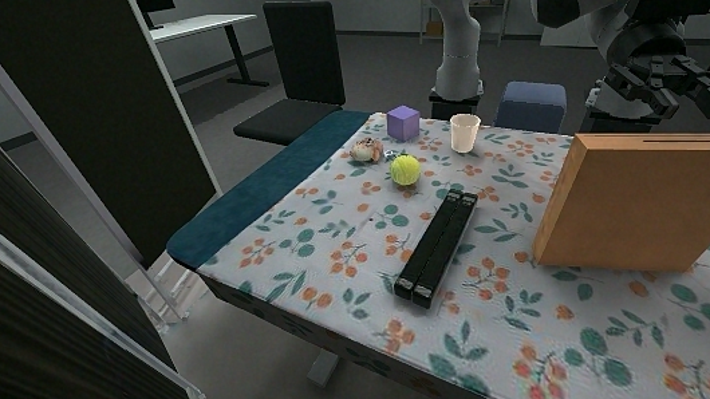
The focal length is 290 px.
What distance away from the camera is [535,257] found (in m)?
0.476

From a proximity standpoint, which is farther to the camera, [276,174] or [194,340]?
[194,340]

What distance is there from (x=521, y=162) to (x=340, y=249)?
491 mm

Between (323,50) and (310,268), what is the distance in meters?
1.362

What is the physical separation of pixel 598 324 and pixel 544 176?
35.5 centimetres

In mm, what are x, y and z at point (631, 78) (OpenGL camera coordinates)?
(372, 163, -355)

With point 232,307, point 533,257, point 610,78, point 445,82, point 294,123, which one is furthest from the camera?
point 294,123

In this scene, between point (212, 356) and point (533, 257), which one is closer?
point (533, 257)

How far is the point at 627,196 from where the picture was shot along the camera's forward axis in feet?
1.153

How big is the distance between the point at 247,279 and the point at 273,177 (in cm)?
30.3

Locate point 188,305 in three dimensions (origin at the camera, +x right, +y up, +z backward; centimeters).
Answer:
(-72.7, -46.8, -138.8)

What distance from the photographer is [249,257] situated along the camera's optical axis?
564 millimetres

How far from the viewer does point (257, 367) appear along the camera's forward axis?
3.733ft

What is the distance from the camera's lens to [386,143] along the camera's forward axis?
32.49 inches

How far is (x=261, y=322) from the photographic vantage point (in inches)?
50.20

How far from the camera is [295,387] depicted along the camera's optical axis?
106.5cm

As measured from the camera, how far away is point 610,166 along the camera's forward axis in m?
0.331
